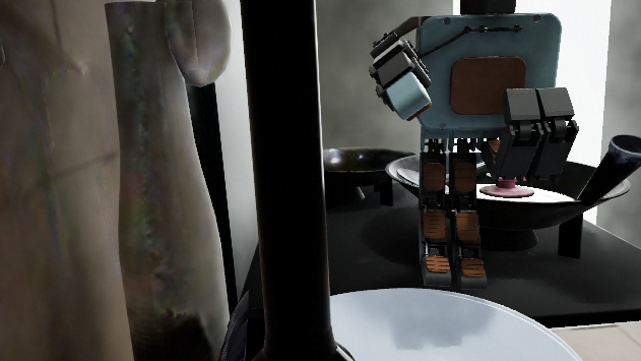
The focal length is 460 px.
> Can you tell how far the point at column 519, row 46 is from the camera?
approx. 13.8 inches
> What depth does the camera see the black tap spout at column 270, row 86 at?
approx. 5.8 inches
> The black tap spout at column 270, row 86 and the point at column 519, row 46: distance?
approx. 10.8 inches
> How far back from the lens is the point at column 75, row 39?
approx. 8.9 inches
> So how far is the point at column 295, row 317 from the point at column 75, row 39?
approx. 6.8 inches
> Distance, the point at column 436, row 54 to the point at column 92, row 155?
approx. 10.0 inches
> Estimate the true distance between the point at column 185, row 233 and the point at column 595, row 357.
approx. 14.0 inches
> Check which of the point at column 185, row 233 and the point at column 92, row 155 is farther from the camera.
the point at column 92, row 155
